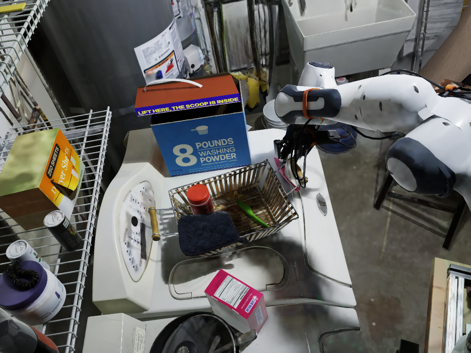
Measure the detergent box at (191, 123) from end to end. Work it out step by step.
Physical size ≈ 32.6 cm
Edges: (185, 78), (199, 173)
Apparent size = sqrt((199 - 185)^2 + (173 - 78)^2) = 96 px
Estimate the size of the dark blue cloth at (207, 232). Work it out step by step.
Physical size ≈ 15.6 cm
Edges: (178, 237), (235, 229)
Apparent size = sqrt((235 - 178)^2 + (237 - 229)^2) = 58 px
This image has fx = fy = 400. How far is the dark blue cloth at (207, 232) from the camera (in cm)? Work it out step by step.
Distance from the camera = focal length * physical size / apparent size = 400 * 15.6 / 58 = 107.6 cm
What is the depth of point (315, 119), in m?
1.000
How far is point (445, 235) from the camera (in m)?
2.134
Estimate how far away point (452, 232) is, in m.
1.991
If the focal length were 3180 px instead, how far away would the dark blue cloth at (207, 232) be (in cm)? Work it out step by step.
Distance from the camera = focal length * physical size / apparent size = 3180 * 15.6 / 58 = 855.3 cm
